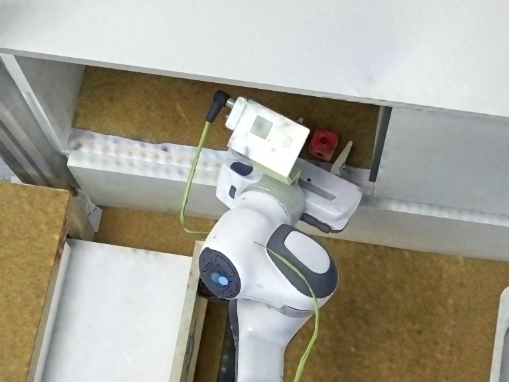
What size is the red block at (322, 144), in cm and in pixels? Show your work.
Actual span: about 4.3 cm
Opposite edges: (318, 157), (328, 131)
Span in pixels = sqrt((328 - 318)^2 + (157 - 131)^2) = 28 px
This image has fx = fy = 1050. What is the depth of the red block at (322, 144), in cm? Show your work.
Distance from the camera = focal length * actual span / span in pixels = 1050 * 4.3 / 28 = 161.2 cm
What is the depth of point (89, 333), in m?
1.686
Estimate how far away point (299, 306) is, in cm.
136.7
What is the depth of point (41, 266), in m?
1.605
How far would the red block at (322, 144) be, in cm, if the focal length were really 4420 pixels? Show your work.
Distance from the camera = focal length * actual span / span in pixels = 4420 * 4.3 / 28 = 678.8 cm
